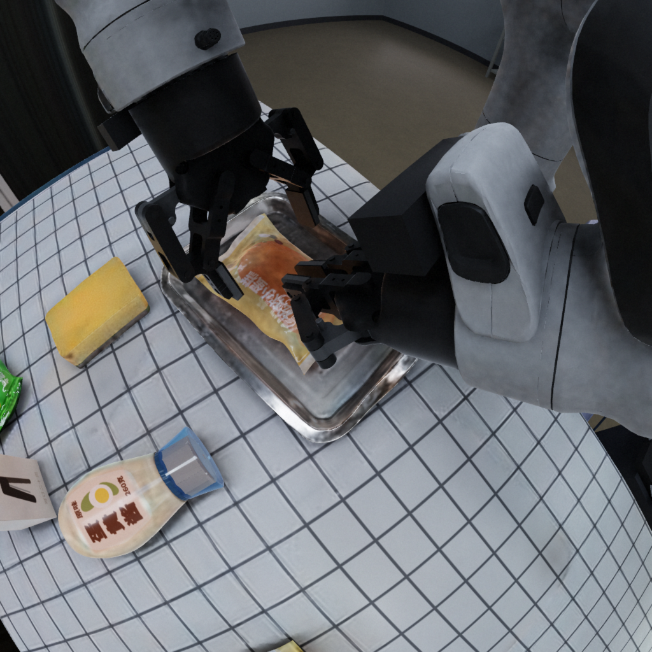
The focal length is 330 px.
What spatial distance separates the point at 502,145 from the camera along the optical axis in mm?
98

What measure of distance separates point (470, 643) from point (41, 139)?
130.7 cm

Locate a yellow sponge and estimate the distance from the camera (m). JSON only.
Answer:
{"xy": [99, 312], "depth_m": 0.276}

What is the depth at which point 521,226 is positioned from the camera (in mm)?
98

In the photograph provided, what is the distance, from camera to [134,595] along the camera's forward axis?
195mm

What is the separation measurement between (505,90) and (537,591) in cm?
51.1

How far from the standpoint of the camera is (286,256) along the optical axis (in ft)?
1.05

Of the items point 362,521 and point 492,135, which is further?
point 362,521

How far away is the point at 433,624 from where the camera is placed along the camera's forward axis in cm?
20.6

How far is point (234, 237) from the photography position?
0.36 m

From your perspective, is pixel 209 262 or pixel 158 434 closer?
pixel 209 262

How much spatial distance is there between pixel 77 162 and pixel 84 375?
0.90m

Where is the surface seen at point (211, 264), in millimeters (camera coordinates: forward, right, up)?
(215, -78, 42)

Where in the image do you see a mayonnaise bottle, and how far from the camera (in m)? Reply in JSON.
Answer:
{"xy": [129, 491], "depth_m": 0.198}

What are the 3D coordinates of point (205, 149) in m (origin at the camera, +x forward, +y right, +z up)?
(0.160, -0.067, 0.098)

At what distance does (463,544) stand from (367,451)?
0.13m

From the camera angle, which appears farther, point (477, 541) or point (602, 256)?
point (477, 541)

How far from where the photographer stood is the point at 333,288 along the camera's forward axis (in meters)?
0.22

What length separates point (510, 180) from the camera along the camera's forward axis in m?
0.10
